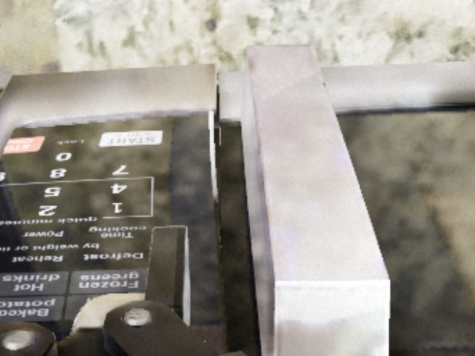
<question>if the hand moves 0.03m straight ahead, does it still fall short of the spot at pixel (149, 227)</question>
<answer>Yes.</answer>
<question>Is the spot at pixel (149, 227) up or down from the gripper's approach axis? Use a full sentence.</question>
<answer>For pointing at the spot at pixel (149, 227), the required vertical shift in the gripper's own frame is down.</answer>
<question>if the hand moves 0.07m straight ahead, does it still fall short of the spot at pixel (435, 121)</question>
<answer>Yes.</answer>
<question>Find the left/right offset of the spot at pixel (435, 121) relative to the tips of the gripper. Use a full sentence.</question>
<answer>Laterally, the spot at pixel (435, 121) lies away from the gripper tips by 0.062m to the right.</answer>
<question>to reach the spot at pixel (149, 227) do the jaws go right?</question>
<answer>No.</answer>
